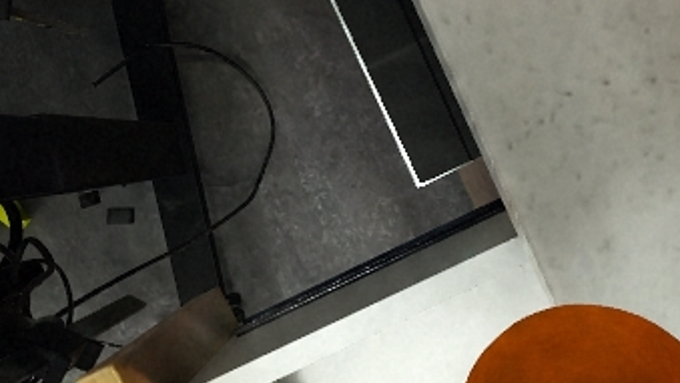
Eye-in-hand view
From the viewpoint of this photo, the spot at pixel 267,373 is 31 cm away.
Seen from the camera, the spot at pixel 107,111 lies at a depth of 115 cm.
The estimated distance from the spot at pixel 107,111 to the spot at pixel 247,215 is 28 cm.
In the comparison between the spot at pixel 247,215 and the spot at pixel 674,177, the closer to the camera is the spot at pixel 674,177.
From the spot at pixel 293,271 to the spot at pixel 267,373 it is 83 cm.
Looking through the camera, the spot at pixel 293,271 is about 113 cm away.
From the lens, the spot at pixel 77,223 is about 117 cm away.
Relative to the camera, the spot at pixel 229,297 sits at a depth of 111 cm.
